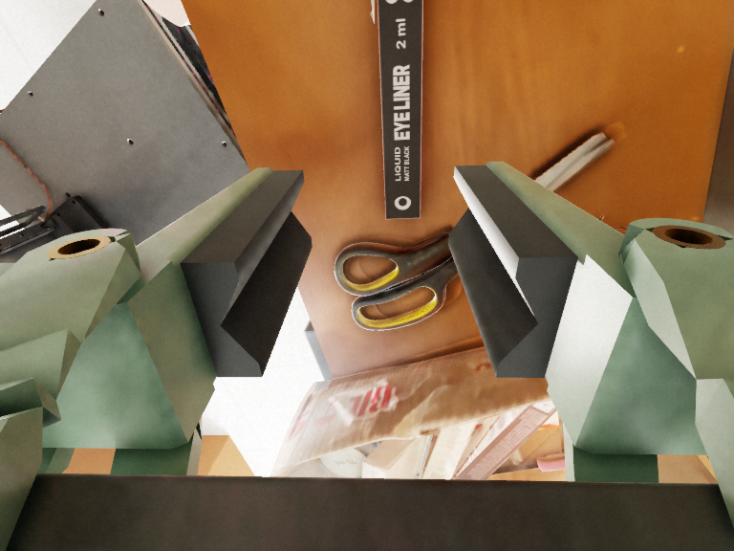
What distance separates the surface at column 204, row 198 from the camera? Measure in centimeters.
approx. 70.8 cm
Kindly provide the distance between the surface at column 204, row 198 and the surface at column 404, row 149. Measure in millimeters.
approx. 604 mm
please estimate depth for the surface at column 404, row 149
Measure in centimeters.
approx. 21.1 cm
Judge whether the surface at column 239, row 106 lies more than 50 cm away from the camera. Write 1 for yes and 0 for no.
0
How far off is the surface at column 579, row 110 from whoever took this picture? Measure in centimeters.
approx. 20.6 cm
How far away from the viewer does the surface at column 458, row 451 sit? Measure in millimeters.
approx. 299 mm
